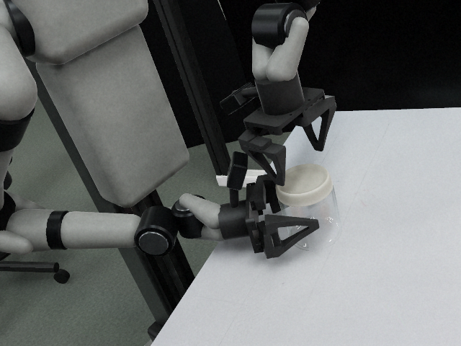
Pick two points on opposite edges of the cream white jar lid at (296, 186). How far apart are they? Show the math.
Physical size ~ 8.1 cm
Endpoints: (276, 192), (331, 178)
Apparent size = sqrt((331 - 276)**2 + (192 - 178)**2) = 57 px
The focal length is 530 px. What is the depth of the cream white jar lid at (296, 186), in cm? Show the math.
Depth = focal length * physical size / apparent size = 530 * 8.1 / 57 = 75.3 cm
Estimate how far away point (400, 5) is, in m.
1.883
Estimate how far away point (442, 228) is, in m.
0.760
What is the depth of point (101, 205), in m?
1.097
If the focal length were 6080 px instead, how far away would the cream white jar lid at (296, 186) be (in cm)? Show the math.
Depth = focal length * physical size / apparent size = 6080 * 8.1 / 57 = 864.0 cm
